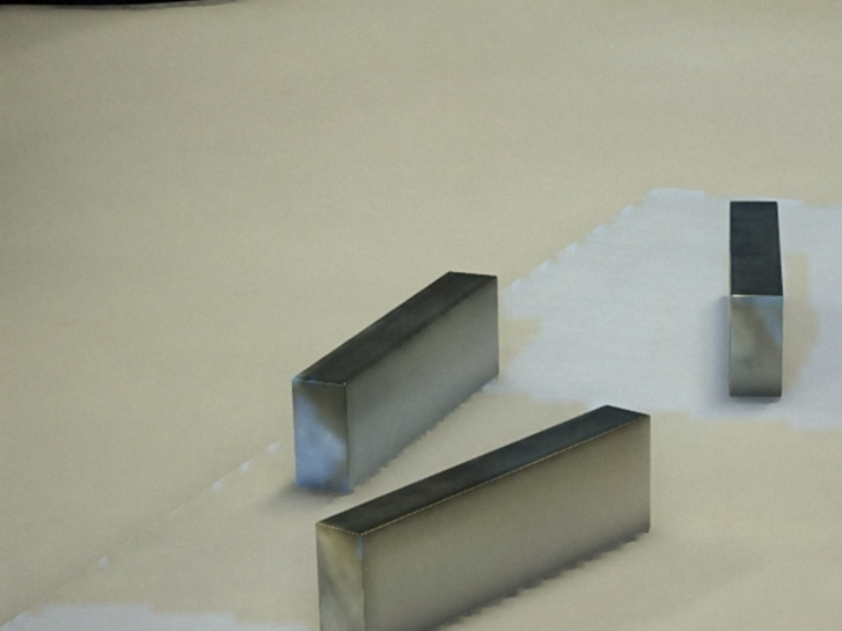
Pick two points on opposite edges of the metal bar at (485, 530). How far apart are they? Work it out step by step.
Physical span ~ 1.8 cm
Opposite edges: (458, 464), (511, 592)
Span in the image = sqrt((511 - 458)**2 + (592 - 464)**2) = 139 px
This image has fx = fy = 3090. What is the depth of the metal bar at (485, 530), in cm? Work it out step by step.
Depth = focal length * physical span / span in the image = 3090 * 1.8 / 139 = 40.0 cm
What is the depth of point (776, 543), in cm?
42.3
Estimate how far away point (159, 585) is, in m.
0.41
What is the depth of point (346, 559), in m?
0.38
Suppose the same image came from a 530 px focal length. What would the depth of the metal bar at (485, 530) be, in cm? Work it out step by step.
Depth = focal length * physical span / span in the image = 530 * 1.8 / 139 = 6.9 cm
